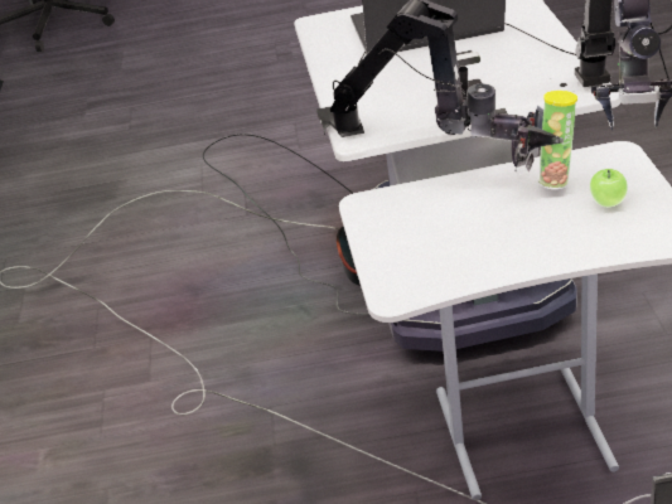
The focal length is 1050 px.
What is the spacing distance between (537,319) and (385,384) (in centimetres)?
45.3

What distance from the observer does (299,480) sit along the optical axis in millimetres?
2652

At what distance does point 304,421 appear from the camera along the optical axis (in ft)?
9.236

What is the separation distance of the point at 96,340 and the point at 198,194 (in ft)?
2.612

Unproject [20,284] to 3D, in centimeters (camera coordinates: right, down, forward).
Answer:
(-105.3, 10.7, 349.3)

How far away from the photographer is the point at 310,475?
2660 mm

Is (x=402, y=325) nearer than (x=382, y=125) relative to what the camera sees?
No

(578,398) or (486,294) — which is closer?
(486,294)

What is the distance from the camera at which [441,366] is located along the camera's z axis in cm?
291.7

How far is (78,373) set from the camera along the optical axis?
10.143 ft

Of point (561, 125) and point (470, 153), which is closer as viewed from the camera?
point (561, 125)

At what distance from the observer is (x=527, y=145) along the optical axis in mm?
2266

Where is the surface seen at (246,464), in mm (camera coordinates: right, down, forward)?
(-232, 551, 2719)

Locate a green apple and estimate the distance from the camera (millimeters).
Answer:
(604, 180), 2250 millimeters

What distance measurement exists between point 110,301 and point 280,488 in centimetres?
101.8

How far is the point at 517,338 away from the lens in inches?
116.80

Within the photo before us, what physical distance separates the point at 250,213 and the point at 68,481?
4.044 ft

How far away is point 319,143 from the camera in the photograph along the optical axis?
3.971 m
